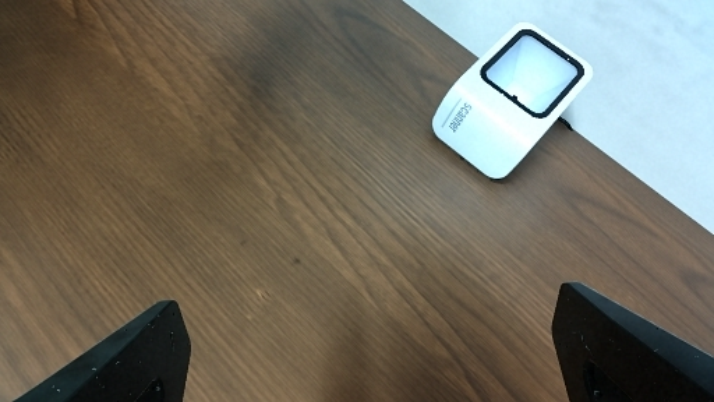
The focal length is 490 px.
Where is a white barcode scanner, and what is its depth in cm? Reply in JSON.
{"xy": [499, 91], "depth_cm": 44.2}
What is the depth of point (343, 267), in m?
0.36
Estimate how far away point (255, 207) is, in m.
0.36
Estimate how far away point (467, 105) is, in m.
0.44
